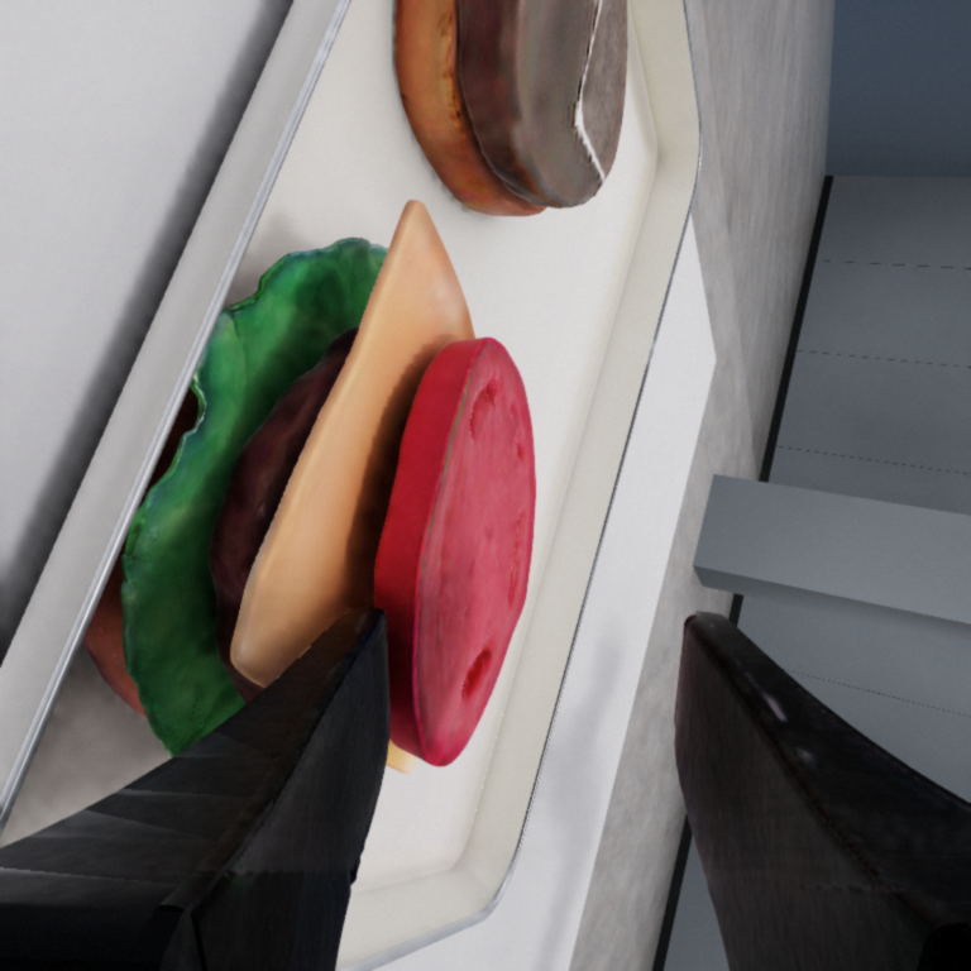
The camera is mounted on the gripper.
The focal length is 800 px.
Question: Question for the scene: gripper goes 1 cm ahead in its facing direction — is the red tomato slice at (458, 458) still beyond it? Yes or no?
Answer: yes

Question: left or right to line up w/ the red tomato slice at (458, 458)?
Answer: left

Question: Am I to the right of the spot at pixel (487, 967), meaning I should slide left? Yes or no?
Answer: yes

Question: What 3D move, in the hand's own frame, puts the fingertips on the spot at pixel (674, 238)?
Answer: 3.0 in to the right, then 1.4 in up, then 12.0 in forward

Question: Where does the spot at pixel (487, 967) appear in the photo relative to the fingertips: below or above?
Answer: below

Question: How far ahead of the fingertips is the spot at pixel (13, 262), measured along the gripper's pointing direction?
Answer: approx. 0.7 in

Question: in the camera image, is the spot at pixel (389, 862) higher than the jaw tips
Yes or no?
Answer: no

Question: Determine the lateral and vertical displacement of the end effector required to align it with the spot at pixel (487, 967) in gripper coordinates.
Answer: 0.4 in to the left, then 11.8 in down

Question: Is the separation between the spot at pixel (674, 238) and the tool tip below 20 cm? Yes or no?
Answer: no

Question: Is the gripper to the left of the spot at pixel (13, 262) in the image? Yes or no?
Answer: no

